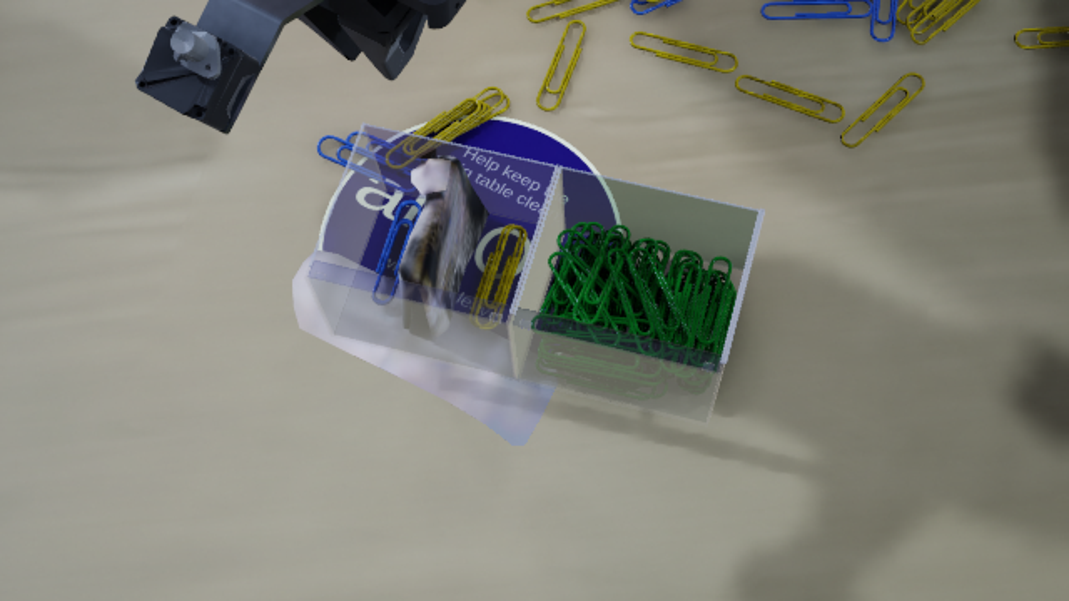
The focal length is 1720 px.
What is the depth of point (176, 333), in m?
0.719
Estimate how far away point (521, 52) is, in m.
0.775
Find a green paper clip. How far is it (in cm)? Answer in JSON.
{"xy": [699, 323], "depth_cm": 68.9}
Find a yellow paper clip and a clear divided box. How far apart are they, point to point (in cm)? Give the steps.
Yellow paper clip: pixel (511, 276), depth ~ 71.7 cm
Clear divided box: pixel (396, 171), depth ~ 72.6 cm
Offset across the image ~ 6.6 cm
Depth offset = 72.6 - 71.7 = 0.9 cm
Straight-line distance = sqrt(offset across the image**2 + depth offset**2) = sqrt(6.6**2 + 0.9**2) = 6.7 cm
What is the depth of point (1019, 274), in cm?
71.4
